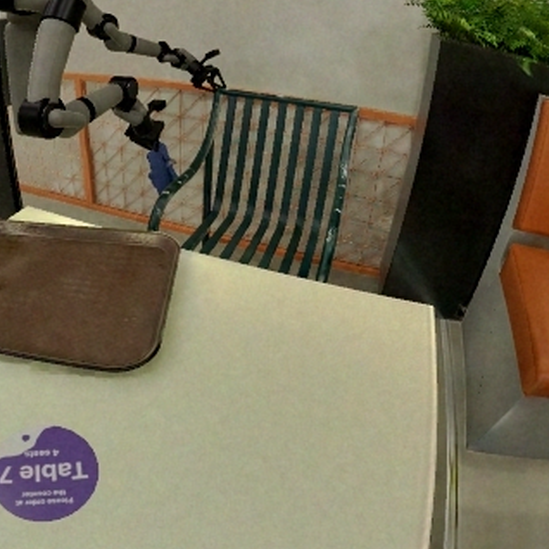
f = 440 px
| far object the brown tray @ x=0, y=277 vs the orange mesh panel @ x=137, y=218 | the orange mesh panel |
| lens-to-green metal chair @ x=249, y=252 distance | 53.5 inches |
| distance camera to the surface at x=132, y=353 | 21.3 inches |
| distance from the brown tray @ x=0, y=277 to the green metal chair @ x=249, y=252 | 32.9 inches |
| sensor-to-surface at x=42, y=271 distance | 25.1 inches |
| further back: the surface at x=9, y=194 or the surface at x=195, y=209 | the surface at x=195, y=209 |
